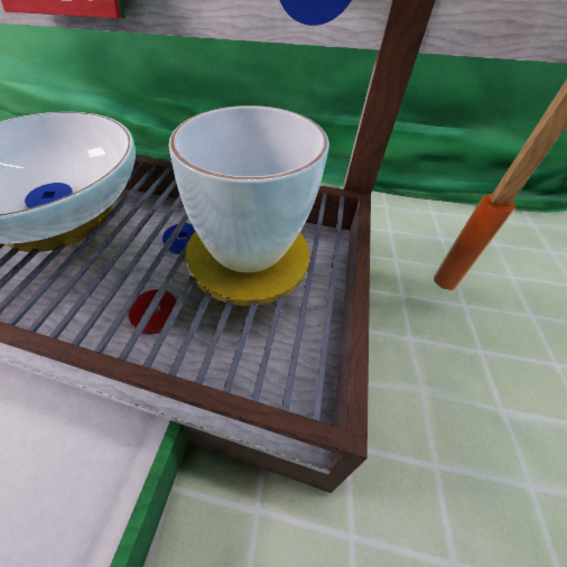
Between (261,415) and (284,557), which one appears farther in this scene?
(284,557)

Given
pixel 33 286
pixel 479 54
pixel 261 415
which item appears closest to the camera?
pixel 261 415

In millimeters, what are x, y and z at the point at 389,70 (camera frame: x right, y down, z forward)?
(59, -126, 178)

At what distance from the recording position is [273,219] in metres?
0.136

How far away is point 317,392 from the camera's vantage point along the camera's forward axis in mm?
153

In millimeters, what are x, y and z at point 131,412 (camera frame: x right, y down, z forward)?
(-94, 73, 197)

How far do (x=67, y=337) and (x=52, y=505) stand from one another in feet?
0.266

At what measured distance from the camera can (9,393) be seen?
193mm

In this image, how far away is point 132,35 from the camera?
28.0cm

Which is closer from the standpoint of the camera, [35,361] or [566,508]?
[35,361]

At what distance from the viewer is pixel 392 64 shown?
17.6cm

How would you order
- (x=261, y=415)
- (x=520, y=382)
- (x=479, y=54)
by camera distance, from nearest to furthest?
(x=261, y=415), (x=479, y=54), (x=520, y=382)

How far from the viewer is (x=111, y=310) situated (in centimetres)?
19.9

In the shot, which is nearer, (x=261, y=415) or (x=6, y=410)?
(x=261, y=415)

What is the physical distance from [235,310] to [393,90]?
6.51 inches

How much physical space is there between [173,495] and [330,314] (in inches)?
4.97

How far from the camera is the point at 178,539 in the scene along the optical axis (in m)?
0.175

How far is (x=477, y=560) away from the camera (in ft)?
0.626

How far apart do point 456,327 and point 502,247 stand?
0.388 ft

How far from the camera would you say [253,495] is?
19.0 cm

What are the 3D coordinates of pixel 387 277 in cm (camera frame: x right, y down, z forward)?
(8.4, -1.2, 29.4)

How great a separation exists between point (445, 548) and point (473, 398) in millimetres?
84

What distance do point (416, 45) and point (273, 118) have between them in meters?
0.087
